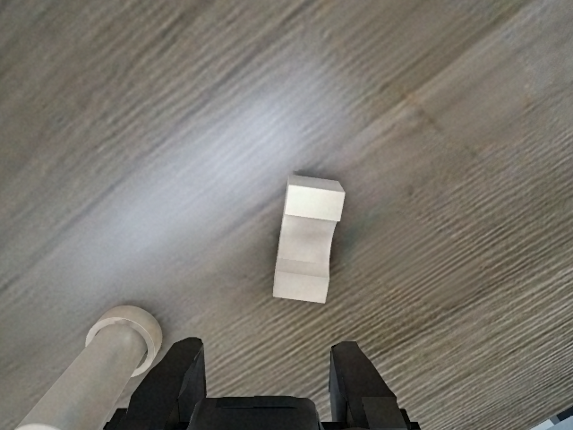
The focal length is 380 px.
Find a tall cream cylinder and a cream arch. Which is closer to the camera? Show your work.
Tall cream cylinder: pixel (84, 408), depth ≈ 16.5 cm
Cream arch: pixel (321, 207), depth ≈ 18.9 cm
Compare the depths: 16.5 < 18.9
Closer to the camera: tall cream cylinder
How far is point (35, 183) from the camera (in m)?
0.216
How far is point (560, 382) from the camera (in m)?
0.249
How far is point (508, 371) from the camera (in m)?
0.246
